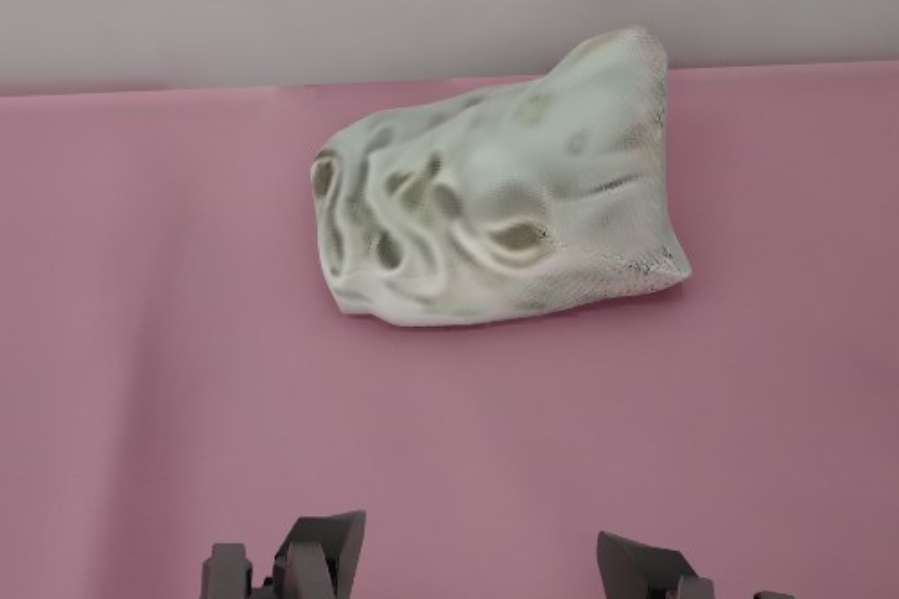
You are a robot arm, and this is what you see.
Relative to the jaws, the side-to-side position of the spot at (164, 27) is 6 in left.
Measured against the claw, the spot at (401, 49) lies left.
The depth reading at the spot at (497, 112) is 16 in.
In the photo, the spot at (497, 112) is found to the right of the gripper.
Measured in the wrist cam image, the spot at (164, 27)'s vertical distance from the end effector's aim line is 8 in up.
